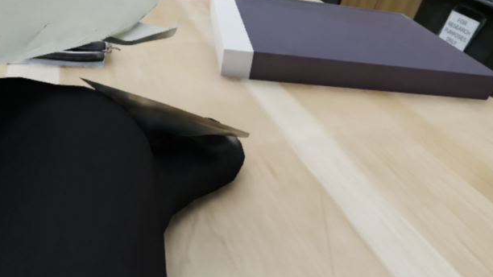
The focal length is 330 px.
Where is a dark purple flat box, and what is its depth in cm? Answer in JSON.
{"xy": [254, 48], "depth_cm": 21.7}
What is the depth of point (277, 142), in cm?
17.4
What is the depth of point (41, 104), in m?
0.09
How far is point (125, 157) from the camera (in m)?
0.09
